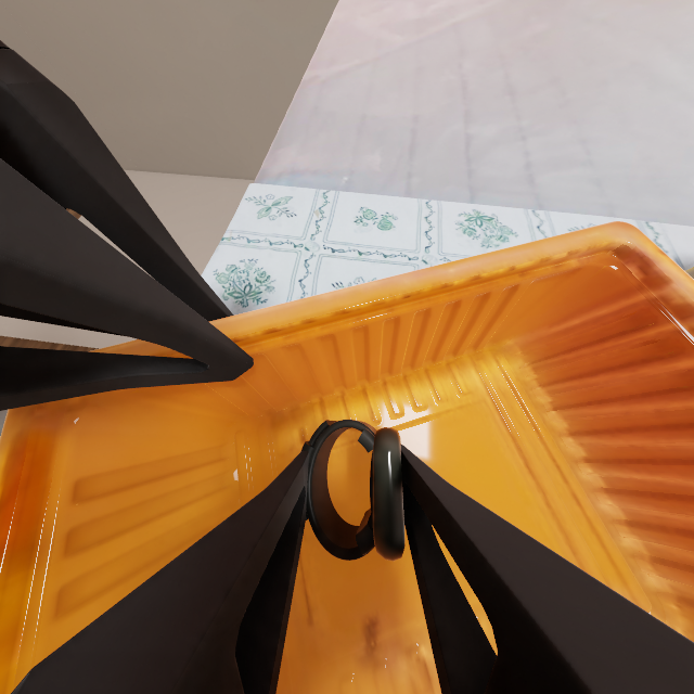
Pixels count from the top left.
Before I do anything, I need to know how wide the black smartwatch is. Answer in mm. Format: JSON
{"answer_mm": 40}
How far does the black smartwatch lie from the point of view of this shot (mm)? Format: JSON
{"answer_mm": 79}
